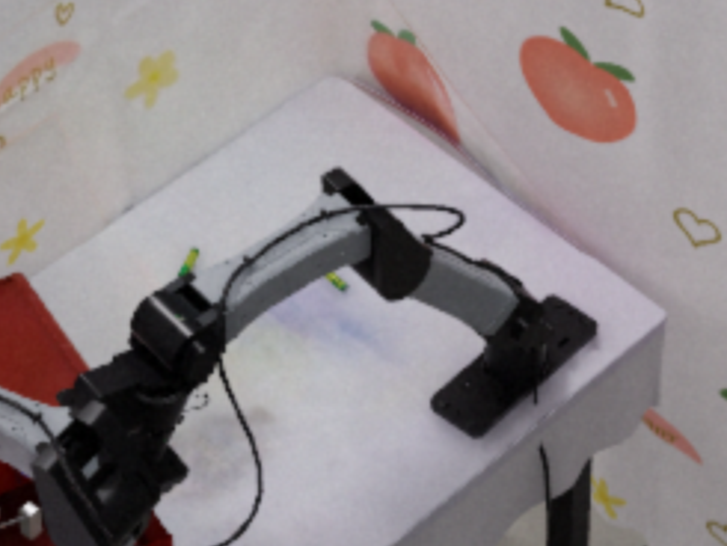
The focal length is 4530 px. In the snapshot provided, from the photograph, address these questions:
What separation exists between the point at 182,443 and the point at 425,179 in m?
0.446

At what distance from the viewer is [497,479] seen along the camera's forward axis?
15.464ft

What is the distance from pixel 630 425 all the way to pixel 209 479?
49.4cm

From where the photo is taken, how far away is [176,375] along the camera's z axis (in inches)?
169.03

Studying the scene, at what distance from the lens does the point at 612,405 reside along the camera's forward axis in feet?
15.847

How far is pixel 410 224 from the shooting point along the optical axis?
4.899 meters

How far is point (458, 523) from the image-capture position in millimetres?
4700

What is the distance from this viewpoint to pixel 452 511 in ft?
15.338

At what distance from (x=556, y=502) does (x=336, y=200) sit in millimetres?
794

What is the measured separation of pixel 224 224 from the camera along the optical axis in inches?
193.01

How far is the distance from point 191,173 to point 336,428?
1.295ft

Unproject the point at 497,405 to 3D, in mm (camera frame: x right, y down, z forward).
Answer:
(139, 137, 4710)

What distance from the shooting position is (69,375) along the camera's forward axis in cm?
448.2

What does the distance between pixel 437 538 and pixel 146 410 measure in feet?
1.587

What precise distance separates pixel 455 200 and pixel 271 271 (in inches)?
25.39

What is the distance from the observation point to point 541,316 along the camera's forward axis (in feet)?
15.280

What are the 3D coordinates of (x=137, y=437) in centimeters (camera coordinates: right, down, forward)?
(-21.5, 15.7, 434.5)

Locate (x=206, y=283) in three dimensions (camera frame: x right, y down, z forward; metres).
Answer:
(-0.148, 0.010, 4.296)
